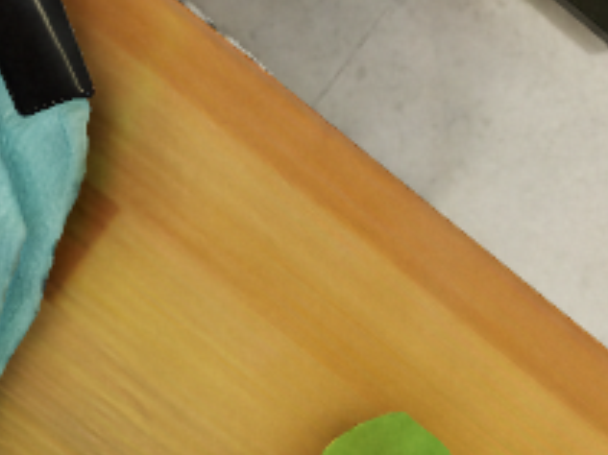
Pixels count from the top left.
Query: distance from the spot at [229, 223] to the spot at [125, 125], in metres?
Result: 0.033 m
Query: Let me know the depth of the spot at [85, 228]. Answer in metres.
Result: 0.188 m
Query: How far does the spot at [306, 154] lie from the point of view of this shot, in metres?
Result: 0.182 m
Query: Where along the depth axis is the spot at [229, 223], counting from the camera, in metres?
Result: 0.185 m
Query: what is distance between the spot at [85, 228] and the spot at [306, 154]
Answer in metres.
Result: 0.057 m
